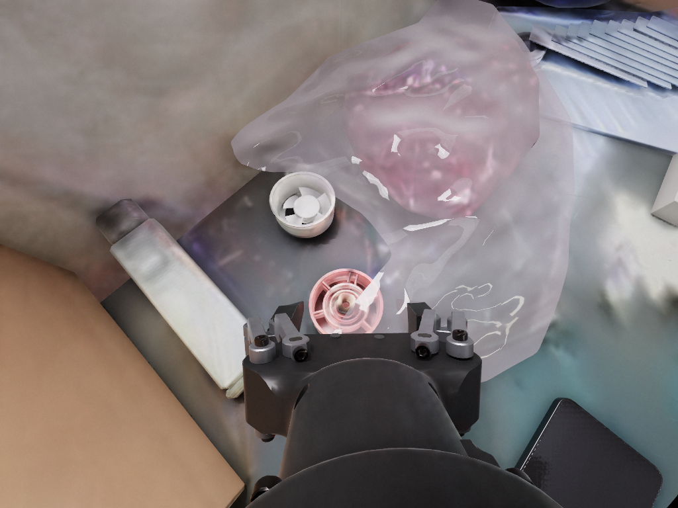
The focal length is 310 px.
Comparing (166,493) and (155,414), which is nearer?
(166,493)

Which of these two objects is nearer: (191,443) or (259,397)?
(259,397)

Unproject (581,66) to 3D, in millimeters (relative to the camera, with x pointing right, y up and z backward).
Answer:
(274, 213, -349)

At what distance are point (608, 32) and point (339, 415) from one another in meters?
0.502

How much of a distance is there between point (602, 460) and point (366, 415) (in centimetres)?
24.2

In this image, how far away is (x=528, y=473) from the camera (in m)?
0.203

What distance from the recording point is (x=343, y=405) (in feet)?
0.238

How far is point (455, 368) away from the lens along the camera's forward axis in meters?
0.111

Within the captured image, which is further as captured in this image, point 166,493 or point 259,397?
point 166,493

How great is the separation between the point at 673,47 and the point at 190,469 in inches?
23.88

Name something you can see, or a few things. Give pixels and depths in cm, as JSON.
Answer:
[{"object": "leaflet", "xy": [537, 35], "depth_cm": 33.8}, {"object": "clear plastic bag", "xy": [423, 138], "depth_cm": 23.0}]

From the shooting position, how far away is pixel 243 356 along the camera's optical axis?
220 millimetres

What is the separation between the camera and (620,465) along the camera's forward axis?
0.671 feet

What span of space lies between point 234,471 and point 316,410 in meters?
0.184

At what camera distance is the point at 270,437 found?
0.394 ft

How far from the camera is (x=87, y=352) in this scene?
7.19 inches

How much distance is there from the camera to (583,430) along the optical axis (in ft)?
0.696

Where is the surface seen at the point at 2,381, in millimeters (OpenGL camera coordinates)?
(-133, -50, -122)
